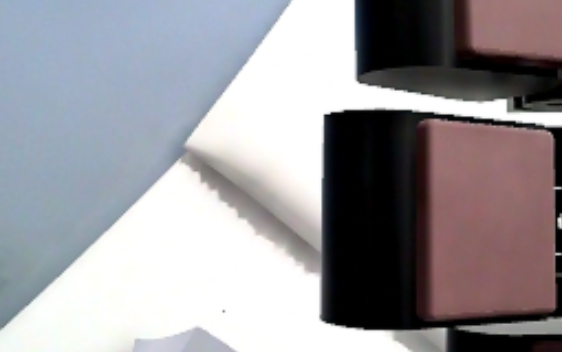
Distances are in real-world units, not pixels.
The direct distance between the spot at (503, 216) and the spot at (124, 69) works out to 0.182 meters.
The direct distance between the spot at (150, 113) and the spot at (441, 271) works out to 0.173 meters.
The direct distance between the spot at (181, 267) and the spot at (532, 161) works out to 0.143 meters.
For the spot at (532, 161) versus the spot at (150, 113), closer to the camera is the spot at (532, 161).
The camera is separated from the spot at (446, 247) by 0.076 meters.
The spot at (124, 69) sits 0.236 meters from the camera.
The depth of the spot at (181, 267) minus the depth of the spot at (503, 216) comes out to 0.127 meters.
The camera is separated from the spot at (441, 271) by 0.076 meters.
